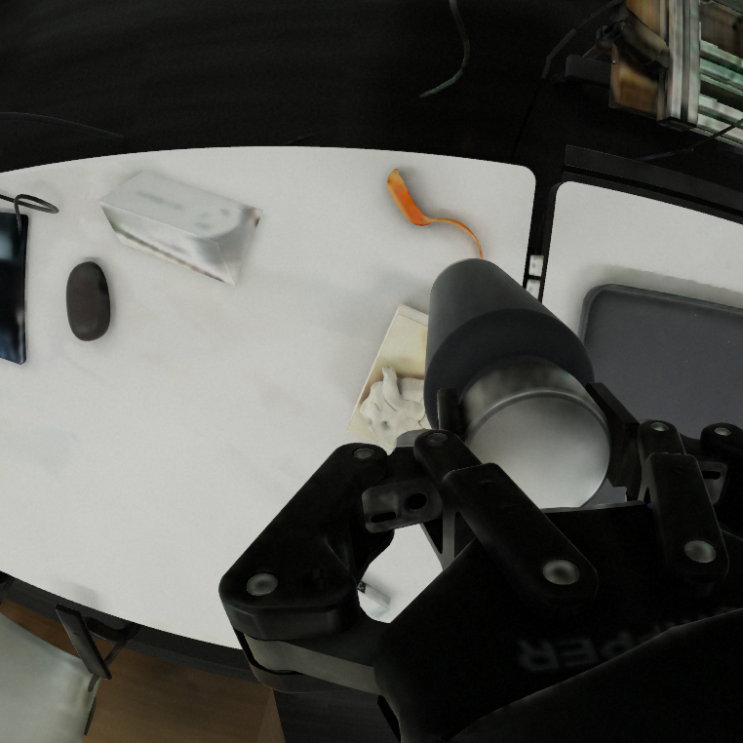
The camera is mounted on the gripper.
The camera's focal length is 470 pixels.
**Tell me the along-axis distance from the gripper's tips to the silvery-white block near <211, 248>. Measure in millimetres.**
301

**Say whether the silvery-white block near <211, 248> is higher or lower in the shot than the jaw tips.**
higher

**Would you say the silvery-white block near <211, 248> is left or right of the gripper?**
left

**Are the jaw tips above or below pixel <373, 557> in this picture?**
above

